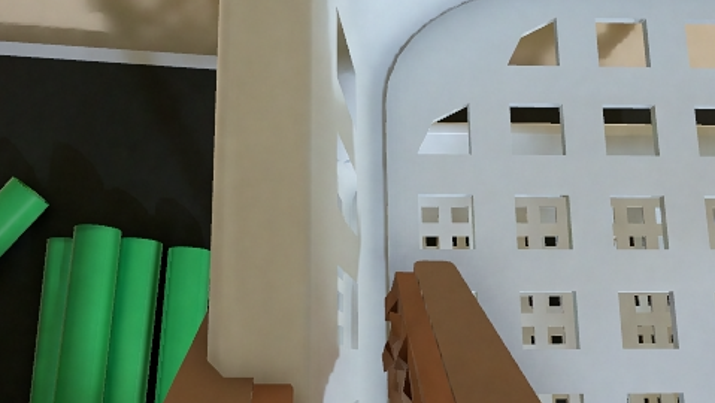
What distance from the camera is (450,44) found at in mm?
96

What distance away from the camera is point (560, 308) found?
0.427 m

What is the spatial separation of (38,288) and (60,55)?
0.599 feet

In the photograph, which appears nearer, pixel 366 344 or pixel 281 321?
pixel 281 321

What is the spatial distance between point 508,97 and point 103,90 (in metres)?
0.455

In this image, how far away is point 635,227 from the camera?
297 mm

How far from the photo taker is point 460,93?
0.308 feet

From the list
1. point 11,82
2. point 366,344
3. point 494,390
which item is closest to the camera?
point 494,390

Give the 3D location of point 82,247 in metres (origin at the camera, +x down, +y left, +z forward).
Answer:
(0.030, 0.182, 0.407)

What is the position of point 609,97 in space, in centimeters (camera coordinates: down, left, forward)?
(-1.5, -3.8, 9.5)

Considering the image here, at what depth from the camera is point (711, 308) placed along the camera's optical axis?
0.088m

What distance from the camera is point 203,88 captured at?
0.492m

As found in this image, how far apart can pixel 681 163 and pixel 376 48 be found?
0.048m

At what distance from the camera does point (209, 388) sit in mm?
44

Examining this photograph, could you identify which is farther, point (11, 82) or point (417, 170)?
point (11, 82)

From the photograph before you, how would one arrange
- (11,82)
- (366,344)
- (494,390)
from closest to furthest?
(494,390) → (366,344) → (11,82)

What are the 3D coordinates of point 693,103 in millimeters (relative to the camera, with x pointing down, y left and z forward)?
(-14, -50, 96)

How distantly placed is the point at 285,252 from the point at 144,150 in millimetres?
459

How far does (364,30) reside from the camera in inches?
3.35

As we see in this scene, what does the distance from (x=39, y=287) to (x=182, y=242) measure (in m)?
0.107

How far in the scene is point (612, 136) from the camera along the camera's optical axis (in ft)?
0.941

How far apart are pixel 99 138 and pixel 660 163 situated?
0.456 metres

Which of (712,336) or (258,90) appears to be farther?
(712,336)
